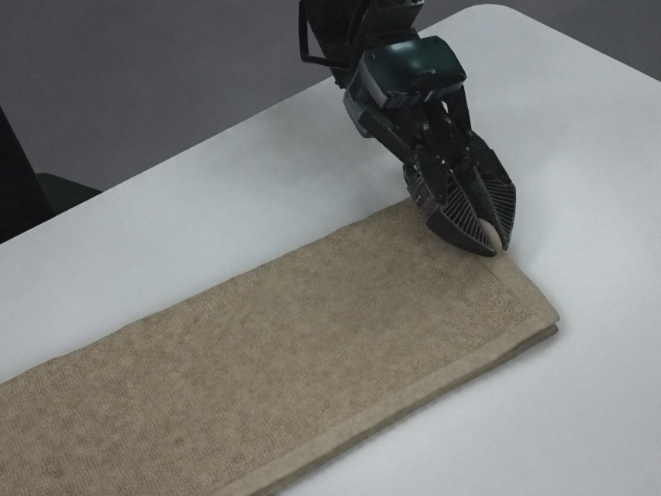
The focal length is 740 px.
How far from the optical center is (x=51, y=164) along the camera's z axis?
1.93 m

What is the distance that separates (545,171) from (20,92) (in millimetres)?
1928

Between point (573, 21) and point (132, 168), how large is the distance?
134.2 centimetres

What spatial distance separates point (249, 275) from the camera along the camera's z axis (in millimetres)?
552

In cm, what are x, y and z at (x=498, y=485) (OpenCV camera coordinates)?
(10.0, 14.1, 43.7)

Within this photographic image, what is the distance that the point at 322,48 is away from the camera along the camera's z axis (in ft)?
2.08

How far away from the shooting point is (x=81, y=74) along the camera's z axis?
2209 mm

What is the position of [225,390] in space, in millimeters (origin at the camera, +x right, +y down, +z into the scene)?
(-69, 94, 490)

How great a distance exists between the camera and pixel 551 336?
0.51m

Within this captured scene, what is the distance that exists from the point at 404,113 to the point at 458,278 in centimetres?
13.4

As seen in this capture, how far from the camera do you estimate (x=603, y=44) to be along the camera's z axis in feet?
6.85

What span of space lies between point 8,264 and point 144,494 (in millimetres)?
254

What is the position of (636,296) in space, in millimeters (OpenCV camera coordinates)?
(218, 34, 521)

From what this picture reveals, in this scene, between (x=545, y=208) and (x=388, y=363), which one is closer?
(x=388, y=363)

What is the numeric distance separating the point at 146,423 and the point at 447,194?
10.19 inches

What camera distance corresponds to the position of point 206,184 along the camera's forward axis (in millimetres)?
648

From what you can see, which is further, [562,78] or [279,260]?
[562,78]

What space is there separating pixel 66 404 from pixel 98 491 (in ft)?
0.23

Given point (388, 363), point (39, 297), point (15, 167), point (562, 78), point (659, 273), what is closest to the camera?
point (388, 363)

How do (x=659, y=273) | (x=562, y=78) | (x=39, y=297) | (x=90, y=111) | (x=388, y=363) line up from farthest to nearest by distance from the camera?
(x=90, y=111)
(x=562, y=78)
(x=39, y=297)
(x=659, y=273)
(x=388, y=363)

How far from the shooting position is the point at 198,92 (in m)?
2.10

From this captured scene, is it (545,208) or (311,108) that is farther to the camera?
(311,108)

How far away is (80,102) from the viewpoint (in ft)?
6.92
